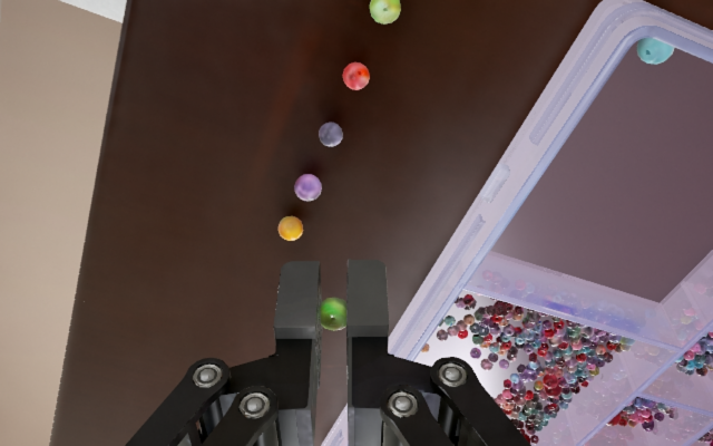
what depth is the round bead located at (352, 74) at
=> around 0.137m
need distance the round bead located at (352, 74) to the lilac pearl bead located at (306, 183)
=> around 0.031m
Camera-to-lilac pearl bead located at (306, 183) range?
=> around 0.155m
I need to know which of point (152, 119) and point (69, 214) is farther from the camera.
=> point (69, 214)
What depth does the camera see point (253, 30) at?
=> around 0.137m
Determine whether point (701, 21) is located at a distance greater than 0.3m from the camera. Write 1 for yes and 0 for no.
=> 0
